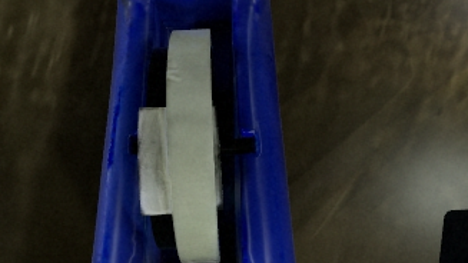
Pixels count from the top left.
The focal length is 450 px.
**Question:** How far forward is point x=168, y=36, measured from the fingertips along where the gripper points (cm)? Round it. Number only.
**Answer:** 14

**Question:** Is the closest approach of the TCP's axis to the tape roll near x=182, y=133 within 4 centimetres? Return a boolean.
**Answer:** true

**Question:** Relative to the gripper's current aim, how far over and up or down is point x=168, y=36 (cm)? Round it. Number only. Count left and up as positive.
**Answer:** (2, 5)

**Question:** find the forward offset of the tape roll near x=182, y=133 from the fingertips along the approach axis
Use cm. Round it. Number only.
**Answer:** 4

